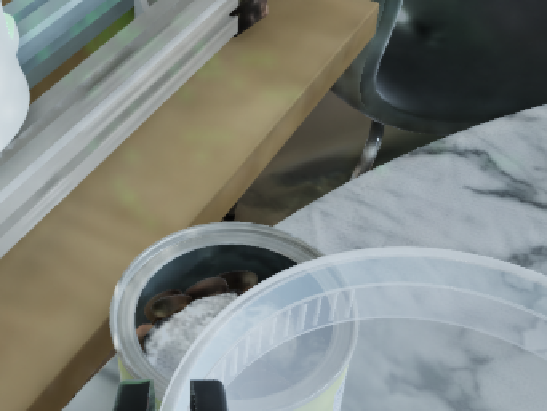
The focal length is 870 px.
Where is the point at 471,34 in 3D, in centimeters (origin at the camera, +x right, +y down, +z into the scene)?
(23.9, -20.8, 109.1)

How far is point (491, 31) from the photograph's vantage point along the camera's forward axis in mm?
1090

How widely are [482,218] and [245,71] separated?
0.652 ft

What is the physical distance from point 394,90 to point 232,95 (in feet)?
1.582

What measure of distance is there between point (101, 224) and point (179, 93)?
122mm

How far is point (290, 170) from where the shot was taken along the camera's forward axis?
157.6 centimetres

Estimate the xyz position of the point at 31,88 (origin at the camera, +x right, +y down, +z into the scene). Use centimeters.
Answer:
(-15.2, -7.4, 53.9)

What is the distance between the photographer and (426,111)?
0.963 meters

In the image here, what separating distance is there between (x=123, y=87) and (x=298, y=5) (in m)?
0.187

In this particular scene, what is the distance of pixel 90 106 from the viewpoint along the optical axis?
467 mm

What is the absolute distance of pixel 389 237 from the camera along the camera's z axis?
419mm

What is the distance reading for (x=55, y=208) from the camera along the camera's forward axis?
1.518ft

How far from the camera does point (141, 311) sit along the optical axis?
0.334 meters

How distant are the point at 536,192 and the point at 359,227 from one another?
94 mm

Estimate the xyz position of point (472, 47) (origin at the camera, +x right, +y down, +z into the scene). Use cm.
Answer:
(23.7, -18.9, 107.2)

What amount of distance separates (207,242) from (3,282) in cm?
14.7

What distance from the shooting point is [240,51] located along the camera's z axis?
0.577 meters

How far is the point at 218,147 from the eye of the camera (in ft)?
1.659
